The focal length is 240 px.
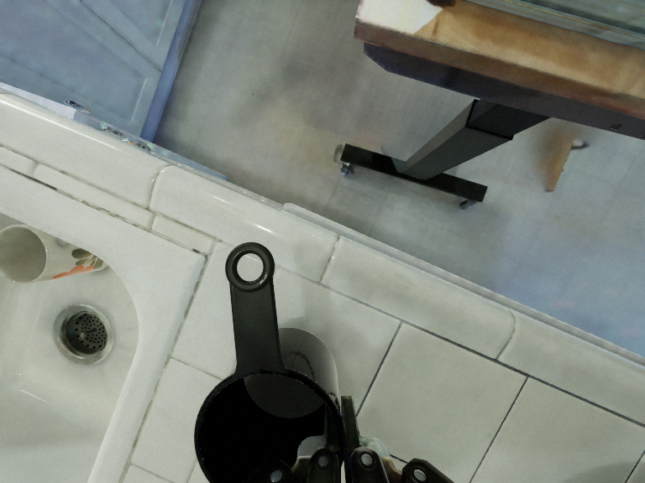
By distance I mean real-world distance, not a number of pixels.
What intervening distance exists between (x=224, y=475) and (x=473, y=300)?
201 mm

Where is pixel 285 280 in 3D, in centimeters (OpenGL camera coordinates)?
(-3.0, -3.2, -19.8)

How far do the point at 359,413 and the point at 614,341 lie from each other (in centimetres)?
158.7

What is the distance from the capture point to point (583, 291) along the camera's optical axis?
1070 millimetres

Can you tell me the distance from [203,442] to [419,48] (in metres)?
0.438

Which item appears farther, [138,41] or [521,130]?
[138,41]

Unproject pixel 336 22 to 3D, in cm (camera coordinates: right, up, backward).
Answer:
(6.0, 95.1, -103.5)

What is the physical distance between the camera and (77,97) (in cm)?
75.3

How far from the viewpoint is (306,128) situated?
1.076m

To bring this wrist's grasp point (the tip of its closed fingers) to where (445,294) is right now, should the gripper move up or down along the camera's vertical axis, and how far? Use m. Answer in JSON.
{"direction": "up", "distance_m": 0.057}

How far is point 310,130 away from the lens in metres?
1.076

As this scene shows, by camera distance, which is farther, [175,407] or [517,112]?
[517,112]

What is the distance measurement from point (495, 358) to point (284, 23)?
1.386 meters

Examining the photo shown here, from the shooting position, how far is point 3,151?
0.202 m

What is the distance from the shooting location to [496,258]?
1.078 meters

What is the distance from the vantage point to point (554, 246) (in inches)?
41.78

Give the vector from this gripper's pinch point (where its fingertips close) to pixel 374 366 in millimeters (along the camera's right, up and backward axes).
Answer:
(34, -5, -61)

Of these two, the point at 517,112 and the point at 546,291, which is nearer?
the point at 517,112

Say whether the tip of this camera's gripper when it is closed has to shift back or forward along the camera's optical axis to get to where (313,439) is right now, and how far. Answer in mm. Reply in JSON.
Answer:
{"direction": "back", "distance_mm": 28}

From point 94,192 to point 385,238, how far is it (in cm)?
101.6

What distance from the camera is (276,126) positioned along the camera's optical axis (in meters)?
1.082

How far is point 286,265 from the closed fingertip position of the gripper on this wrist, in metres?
0.106

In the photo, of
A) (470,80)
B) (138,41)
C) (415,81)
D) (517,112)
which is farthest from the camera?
(415,81)

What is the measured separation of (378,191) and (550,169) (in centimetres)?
74.3

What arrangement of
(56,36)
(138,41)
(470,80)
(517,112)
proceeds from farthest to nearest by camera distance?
(138,41)
(56,36)
(517,112)
(470,80)

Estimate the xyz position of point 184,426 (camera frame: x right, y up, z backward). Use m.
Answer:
(-0.123, -0.165, -0.213)

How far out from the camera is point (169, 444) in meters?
0.215
